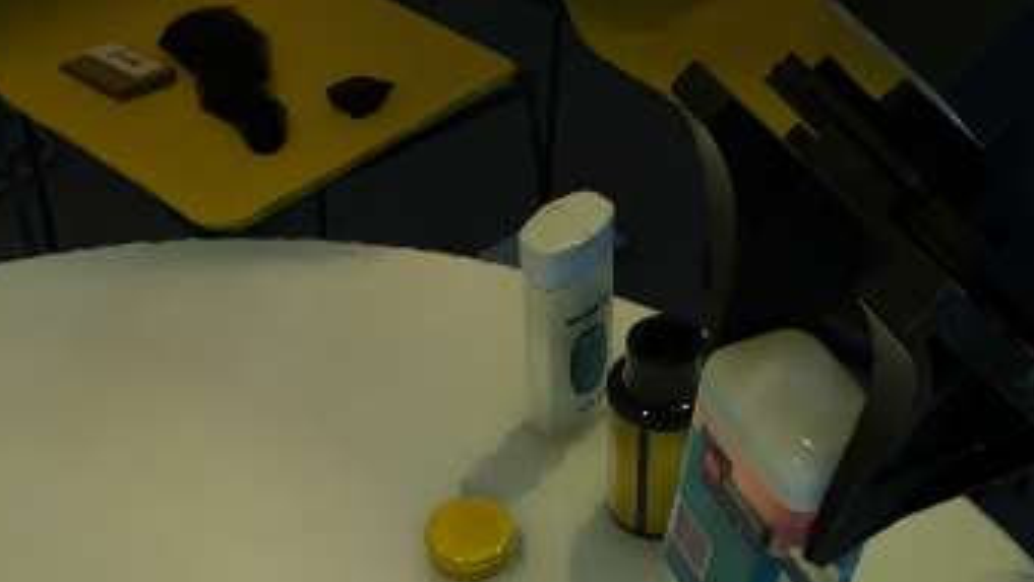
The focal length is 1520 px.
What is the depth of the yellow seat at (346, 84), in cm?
155.4
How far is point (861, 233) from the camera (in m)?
0.45
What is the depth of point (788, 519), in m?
0.43
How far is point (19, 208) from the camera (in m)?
2.09
